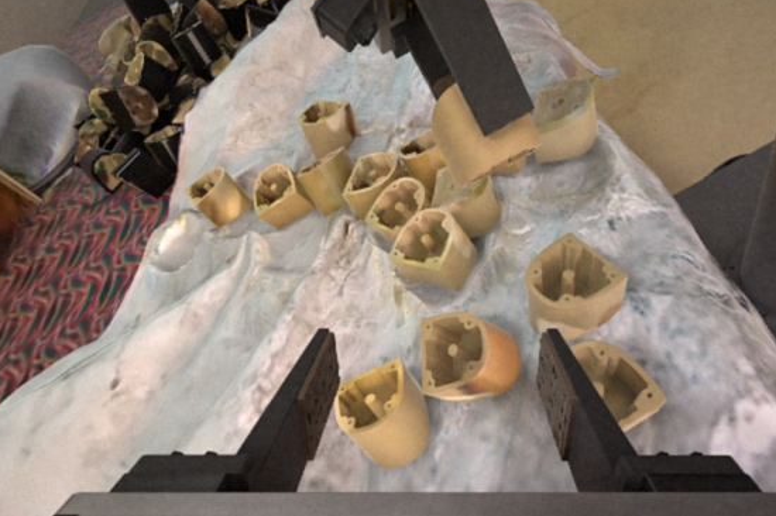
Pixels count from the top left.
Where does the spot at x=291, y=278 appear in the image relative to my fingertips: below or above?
above
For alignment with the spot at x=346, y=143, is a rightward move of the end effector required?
no
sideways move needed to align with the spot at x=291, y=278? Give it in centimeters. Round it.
left 13 centimeters
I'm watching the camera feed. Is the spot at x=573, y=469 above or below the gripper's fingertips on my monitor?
below
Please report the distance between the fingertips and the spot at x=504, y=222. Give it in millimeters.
roughly 199 millimeters
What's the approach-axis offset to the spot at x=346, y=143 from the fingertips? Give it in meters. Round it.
roughly 0.36 meters
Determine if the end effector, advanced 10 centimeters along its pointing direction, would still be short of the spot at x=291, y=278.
yes
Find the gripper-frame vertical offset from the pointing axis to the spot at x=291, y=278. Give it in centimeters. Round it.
down 5 centimeters
